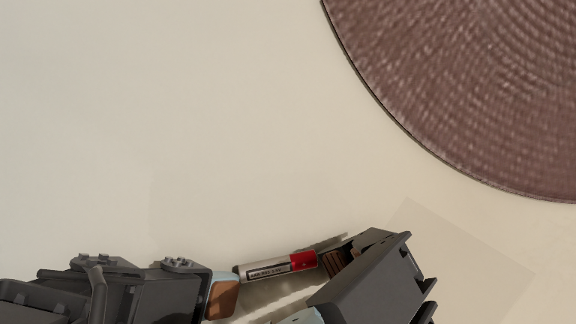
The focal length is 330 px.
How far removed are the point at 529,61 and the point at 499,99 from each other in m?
0.027

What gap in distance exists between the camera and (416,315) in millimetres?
115

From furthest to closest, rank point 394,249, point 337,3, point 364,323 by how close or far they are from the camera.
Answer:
point 337,3, point 394,249, point 364,323

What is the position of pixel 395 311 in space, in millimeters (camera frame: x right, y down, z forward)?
(32, 44, 97)

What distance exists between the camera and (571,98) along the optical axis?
0.196 m

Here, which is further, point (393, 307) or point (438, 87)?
point (438, 87)

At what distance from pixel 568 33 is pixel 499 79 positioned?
0.049m

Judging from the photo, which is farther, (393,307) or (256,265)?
(256,265)

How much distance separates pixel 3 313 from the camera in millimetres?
89

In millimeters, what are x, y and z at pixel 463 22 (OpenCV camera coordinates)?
(98, -78, 183)

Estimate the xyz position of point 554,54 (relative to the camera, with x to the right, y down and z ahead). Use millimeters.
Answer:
(155, -63, 191)

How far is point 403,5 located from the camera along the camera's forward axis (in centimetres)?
17.9

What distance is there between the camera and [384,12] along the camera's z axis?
0.178 m

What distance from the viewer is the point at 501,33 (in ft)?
0.611

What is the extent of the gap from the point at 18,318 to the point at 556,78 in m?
0.269

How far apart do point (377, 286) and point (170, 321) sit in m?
0.098

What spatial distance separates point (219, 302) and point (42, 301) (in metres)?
0.080

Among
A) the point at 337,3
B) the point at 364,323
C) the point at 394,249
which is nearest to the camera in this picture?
the point at 364,323

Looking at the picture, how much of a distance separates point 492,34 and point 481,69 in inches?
0.79

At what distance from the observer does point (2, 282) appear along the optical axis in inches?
3.97

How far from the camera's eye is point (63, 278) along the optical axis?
4.16 inches

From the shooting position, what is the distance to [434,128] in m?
0.189

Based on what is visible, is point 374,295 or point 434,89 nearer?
point 374,295
